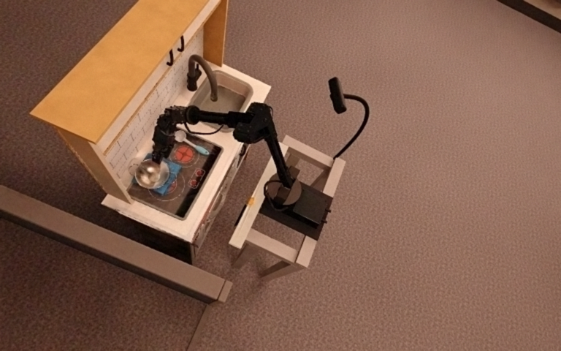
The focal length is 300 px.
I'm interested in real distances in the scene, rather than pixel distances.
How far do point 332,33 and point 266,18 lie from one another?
51.7cm

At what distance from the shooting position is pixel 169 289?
1.401m

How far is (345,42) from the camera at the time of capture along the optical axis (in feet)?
7.685

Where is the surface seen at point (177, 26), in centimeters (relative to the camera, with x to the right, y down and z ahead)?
(-21.7, -31.2, 63.9)

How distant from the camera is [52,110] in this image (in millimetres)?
507

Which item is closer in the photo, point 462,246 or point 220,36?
point 220,36

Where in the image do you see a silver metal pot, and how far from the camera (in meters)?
[153,173], 0.930 meters

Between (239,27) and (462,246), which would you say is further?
(239,27)

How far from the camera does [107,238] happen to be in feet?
2.069

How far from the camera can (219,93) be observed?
119.0 centimetres

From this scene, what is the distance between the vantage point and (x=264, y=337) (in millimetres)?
1416

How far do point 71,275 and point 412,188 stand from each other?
1899 millimetres

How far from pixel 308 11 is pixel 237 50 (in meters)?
0.748

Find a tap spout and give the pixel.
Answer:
(200, 61)

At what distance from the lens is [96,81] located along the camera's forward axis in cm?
54.7

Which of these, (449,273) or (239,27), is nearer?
(449,273)

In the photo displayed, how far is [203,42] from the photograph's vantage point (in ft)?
3.575

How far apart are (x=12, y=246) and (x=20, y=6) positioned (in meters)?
1.429

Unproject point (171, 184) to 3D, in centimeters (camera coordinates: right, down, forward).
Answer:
(-33.6, 2.8, 93.6)
